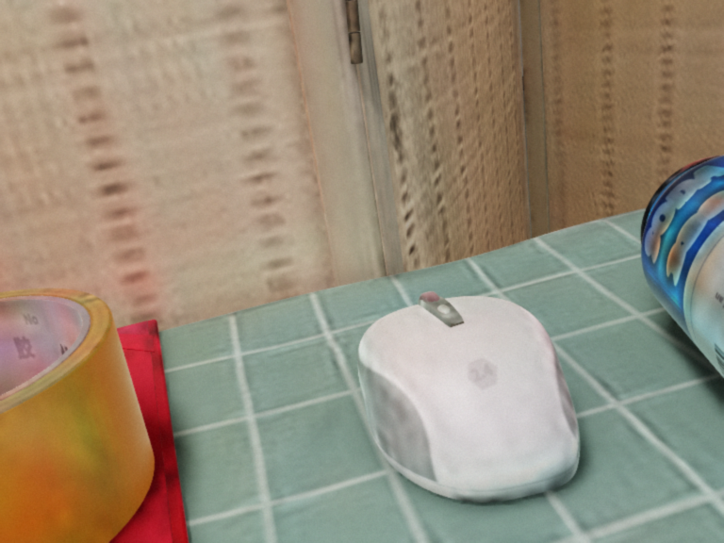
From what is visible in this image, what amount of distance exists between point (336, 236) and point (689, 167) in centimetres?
16.8

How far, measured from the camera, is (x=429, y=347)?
228 millimetres

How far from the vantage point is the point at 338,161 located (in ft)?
1.21

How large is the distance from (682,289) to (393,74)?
0.731ft

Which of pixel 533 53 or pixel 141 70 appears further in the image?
pixel 533 53

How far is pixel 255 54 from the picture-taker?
345 mm

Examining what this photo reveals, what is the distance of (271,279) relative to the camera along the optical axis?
38.3 centimetres

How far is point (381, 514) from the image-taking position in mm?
217

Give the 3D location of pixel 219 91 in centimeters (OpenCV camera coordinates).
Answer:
(-6.4, -8.0, 34.6)

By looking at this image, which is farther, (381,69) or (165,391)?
(381,69)

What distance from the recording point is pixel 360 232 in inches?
15.12

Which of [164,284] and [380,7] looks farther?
[380,7]

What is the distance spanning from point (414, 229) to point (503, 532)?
0.859ft

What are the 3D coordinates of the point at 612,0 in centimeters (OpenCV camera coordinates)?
(22.5, -24.4, 69.7)

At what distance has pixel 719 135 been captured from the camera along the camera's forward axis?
649mm

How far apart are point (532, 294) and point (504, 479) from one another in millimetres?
134

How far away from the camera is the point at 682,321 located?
0.806 ft
